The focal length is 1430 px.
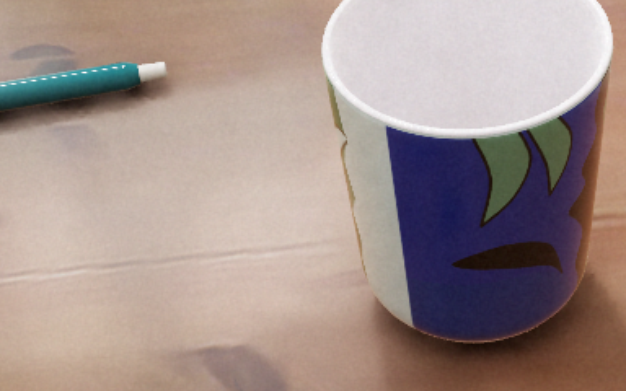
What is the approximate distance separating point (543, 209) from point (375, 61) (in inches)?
2.98

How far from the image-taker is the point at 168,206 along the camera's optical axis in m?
0.509

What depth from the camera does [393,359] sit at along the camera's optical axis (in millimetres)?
450

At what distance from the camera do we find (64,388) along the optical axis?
17.99 inches

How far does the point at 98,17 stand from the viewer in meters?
0.590

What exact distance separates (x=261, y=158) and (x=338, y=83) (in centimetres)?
13.4

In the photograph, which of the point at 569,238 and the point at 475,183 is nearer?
the point at 475,183

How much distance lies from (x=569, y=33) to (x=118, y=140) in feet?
0.619

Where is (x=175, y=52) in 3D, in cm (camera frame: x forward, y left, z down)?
(56.9, 5.4, -5.6)

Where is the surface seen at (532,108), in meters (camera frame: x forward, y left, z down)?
(0.456, -0.070, -0.028)

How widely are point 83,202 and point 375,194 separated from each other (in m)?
0.147

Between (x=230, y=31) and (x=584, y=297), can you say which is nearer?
(x=584, y=297)

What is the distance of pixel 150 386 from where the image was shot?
0.454m

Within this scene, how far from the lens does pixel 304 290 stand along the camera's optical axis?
0.474m

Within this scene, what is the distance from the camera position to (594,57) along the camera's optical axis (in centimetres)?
41.1

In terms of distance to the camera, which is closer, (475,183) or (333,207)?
(475,183)

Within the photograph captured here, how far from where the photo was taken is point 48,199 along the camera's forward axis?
1.698 ft
